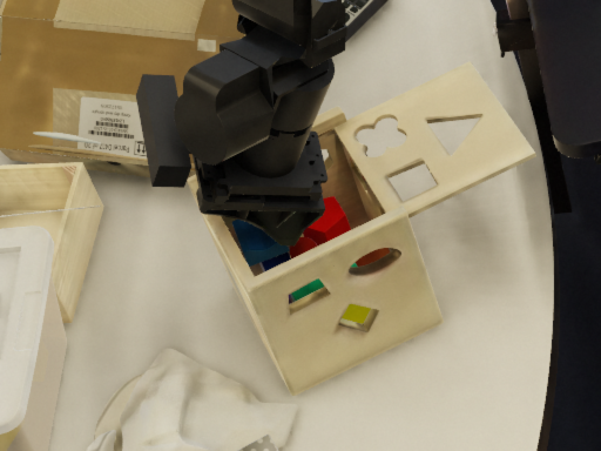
Q: i need the depth for the wooden shape sorter cube at (380, 213)
(Unit: feet)
A: 6.2
Q: Is the surface at (464, 287) nearer the camera than the surface at (559, 244) is? Yes or no?
A: yes
Q: How far does the wooden shape sorter cube at (380, 213) sit from the surface at (559, 244), in feet?
A: 3.5
Q: Distance between the surface at (464, 287) and the surface at (547, 320) please
(Unit: feet)
A: 0.3
Q: Distance of the surface at (547, 320) from the lens, in feet?
A: 6.2
Q: what depth is the surface at (269, 376) at
(Unit: feet)
A: 6.4
Q: In this picture, how far from the camera is the surface at (132, 130), in feet?
A: 6.8
Q: How far back from the lens is the surface at (424, 73), in feet?
A: 6.9
